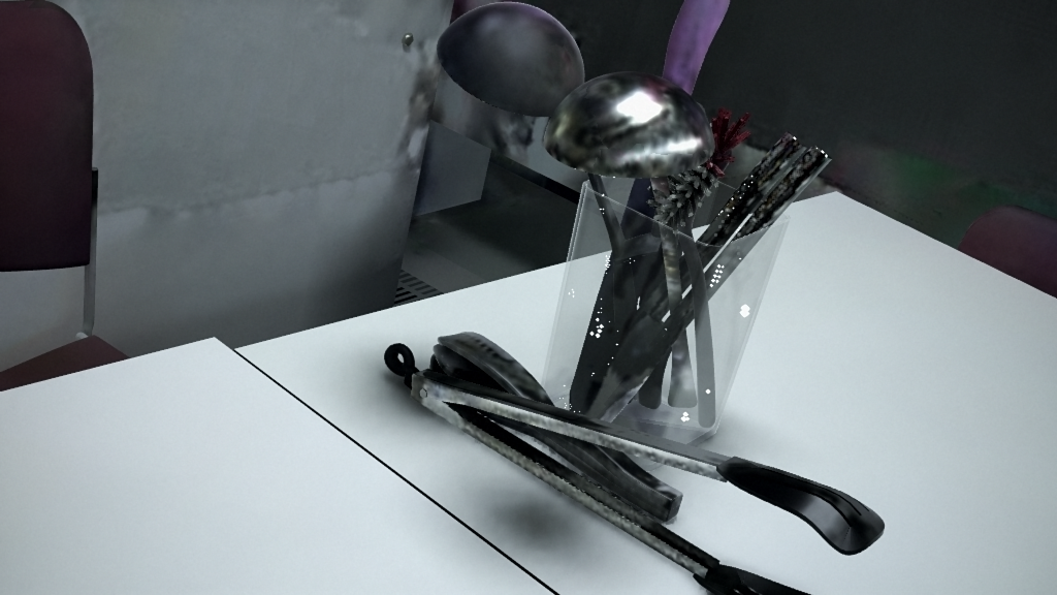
how wide the silver ladle @ (631, 142) is?
[1] 15.4 centimetres
[2] 8.0 centimetres
-> [2]
Taking depth into account, what's the distance between the silver ladle @ (631, 142) and the dish brush @ (698, 180)?
[1] 12.0 centimetres
[2] 8.2 centimetres
-> [1]
